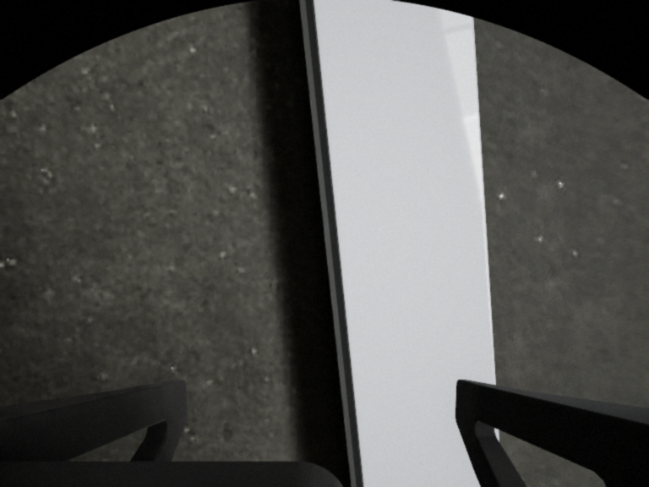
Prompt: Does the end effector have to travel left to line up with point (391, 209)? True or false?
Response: False.

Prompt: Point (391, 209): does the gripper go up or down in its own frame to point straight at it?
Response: up

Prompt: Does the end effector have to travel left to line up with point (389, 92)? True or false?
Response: False.

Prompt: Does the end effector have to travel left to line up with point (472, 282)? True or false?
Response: False.

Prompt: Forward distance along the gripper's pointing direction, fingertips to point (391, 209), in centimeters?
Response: 4.8

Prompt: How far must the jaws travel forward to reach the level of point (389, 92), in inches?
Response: 1.9

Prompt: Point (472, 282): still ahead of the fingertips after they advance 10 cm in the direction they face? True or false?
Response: False.

